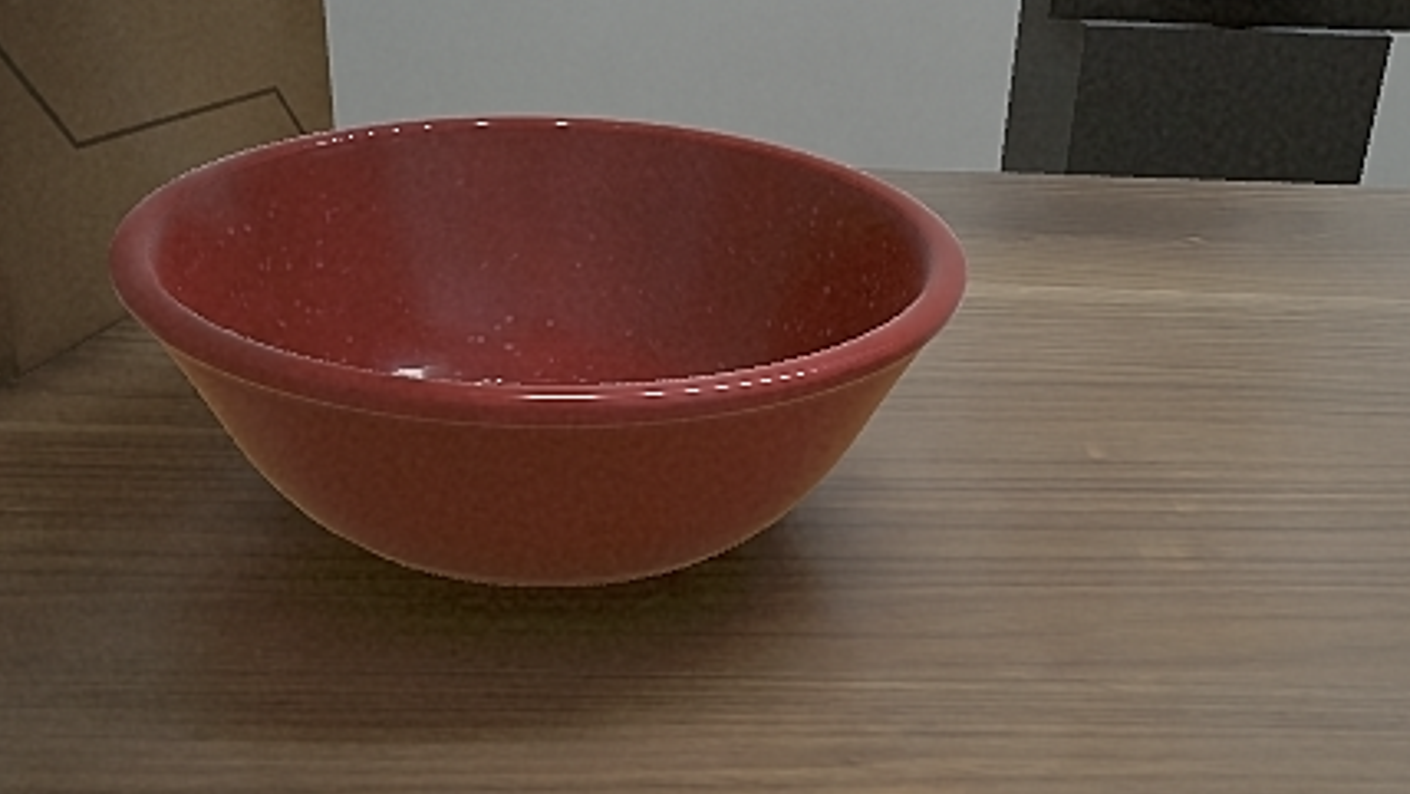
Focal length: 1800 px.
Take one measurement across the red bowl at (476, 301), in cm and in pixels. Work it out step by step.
Actual span ≈ 12.6 cm
Edges: (168, 350), (919, 350)
Span in the image = 919 - 168 = 751 px
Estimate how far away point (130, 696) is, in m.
0.303
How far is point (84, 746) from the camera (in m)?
0.291
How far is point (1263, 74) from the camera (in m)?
0.817
